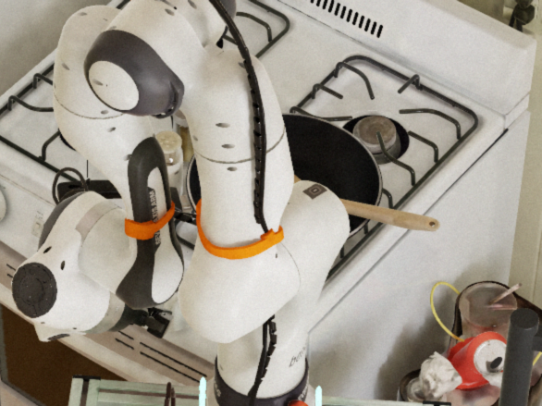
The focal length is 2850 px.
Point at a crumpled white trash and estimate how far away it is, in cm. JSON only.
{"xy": [433, 385], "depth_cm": 404.6}
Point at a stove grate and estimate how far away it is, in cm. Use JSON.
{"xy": [13, 98], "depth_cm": 410.5}
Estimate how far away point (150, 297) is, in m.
3.556
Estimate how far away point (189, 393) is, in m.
3.775
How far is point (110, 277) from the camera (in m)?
3.567
